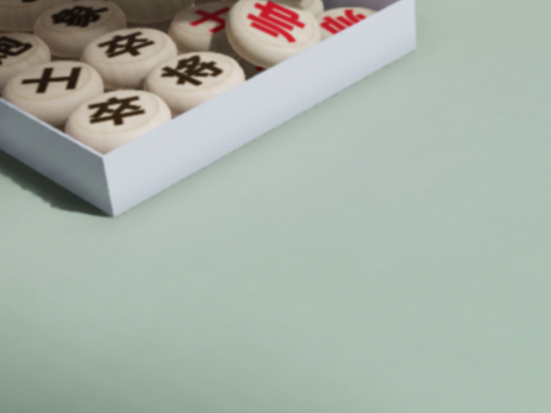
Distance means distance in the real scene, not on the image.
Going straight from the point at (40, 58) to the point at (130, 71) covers 2.9 centimeters.
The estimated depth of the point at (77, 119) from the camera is 32.5 centimeters.
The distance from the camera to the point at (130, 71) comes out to 34.7 centimeters.
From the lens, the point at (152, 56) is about 35.0 centimeters away.
